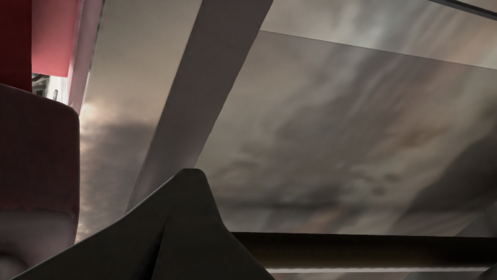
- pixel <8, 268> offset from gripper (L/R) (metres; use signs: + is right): -0.051
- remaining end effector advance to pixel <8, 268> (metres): 0.014
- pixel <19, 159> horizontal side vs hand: left
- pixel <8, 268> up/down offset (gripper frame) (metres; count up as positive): -0.034
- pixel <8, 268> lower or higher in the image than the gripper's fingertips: lower
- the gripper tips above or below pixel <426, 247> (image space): above
